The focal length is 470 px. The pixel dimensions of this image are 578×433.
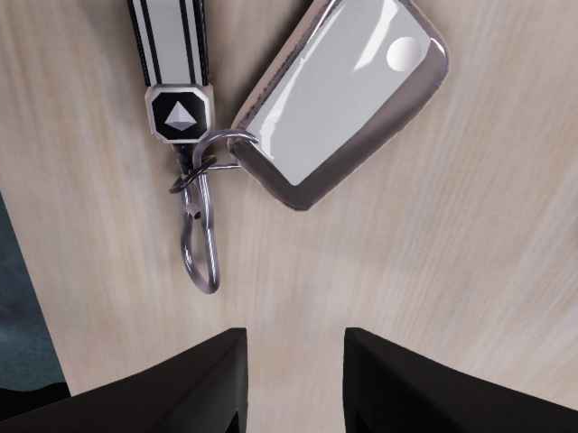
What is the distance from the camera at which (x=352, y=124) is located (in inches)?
5.09

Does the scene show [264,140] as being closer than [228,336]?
No

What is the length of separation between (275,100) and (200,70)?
0.021 m

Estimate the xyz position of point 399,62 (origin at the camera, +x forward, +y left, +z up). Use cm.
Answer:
(11.9, -2.8, 3.9)

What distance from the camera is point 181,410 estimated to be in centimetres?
3.7

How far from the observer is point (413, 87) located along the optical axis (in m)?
0.125

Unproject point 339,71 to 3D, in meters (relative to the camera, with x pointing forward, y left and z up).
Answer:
(0.119, -0.013, 0.037)

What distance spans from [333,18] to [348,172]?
0.046m

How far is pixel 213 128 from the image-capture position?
132 millimetres

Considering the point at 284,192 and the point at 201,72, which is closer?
the point at 201,72

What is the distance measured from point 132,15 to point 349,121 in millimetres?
60

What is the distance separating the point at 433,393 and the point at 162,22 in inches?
4.08

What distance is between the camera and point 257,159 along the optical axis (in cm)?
13.5

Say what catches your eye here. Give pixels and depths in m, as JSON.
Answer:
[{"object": "key fob keychain", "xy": [308, 138], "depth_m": 0.130}]

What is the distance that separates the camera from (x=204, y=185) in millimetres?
139

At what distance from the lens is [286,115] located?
12.6cm

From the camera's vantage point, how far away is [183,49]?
0.117 meters

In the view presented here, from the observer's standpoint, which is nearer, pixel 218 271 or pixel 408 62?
pixel 408 62
